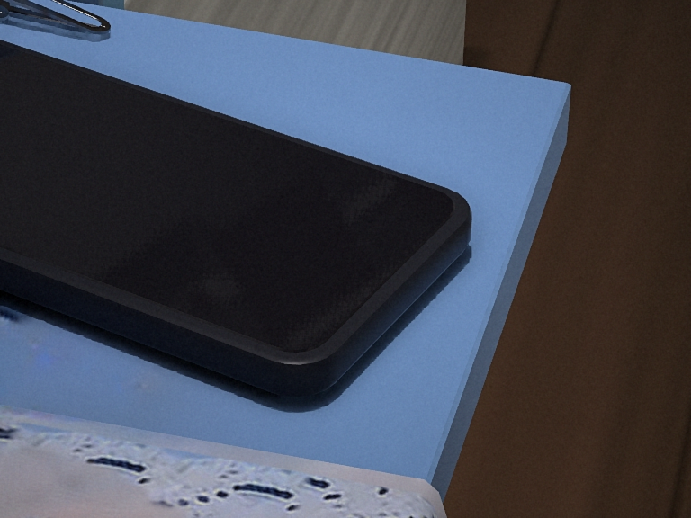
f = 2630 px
which one is more distant the black phone seen at 257,269 or the hair clip seen at 67,21
Answer in a sentence. Answer: For the black phone seen at 257,269 versus the hair clip seen at 67,21, the deeper object is the hair clip.
Quick one: the surface at 657,283 or the surface at 246,322, which is farther out from the camera? Answer in a sentence. Answer: Between the surface at 246,322 and the surface at 657,283, the more distant from the lens is the surface at 657,283.
Estimate how far from the lens the surface at 58,92 is. (Unit: inches) Tell me briefly. Answer: The surface at 58,92 sits 24.1 inches from the camera.
